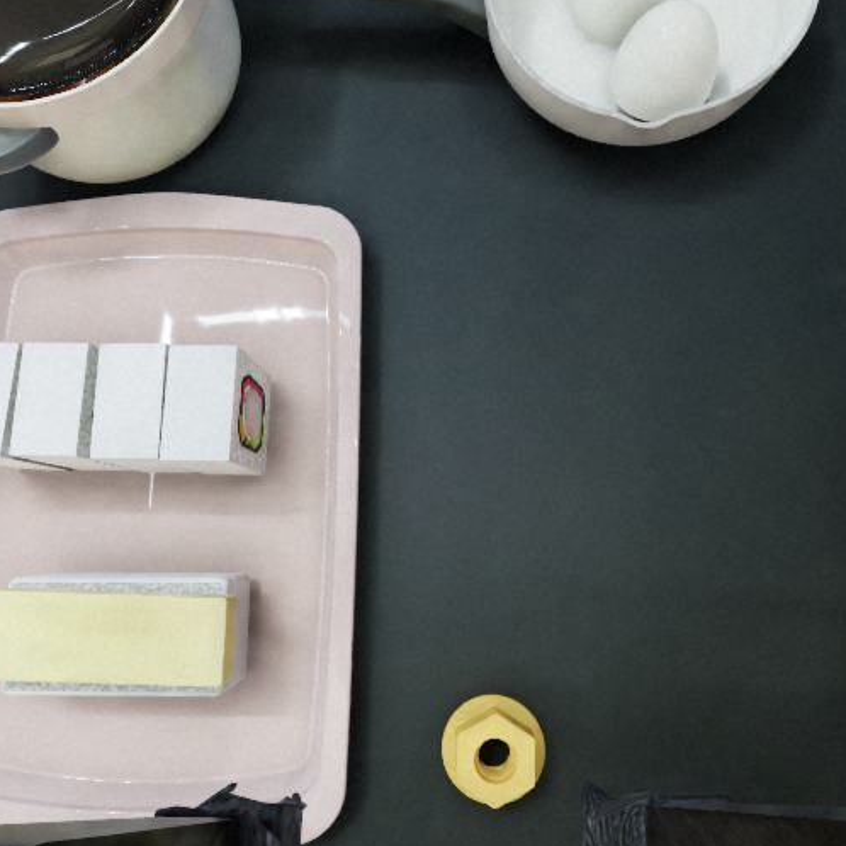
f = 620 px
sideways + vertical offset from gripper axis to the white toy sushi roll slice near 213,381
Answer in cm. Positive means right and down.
[-6.8, -9.4]
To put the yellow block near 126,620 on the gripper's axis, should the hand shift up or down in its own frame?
up
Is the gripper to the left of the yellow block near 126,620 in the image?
no
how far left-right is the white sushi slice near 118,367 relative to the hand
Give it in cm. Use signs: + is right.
-9.8
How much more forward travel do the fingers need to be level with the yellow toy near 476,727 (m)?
0.090
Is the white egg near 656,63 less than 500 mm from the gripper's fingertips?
yes
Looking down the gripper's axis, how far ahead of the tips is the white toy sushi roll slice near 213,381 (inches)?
2.8
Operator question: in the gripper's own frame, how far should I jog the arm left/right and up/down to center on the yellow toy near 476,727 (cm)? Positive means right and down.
[1.3, 1.4]
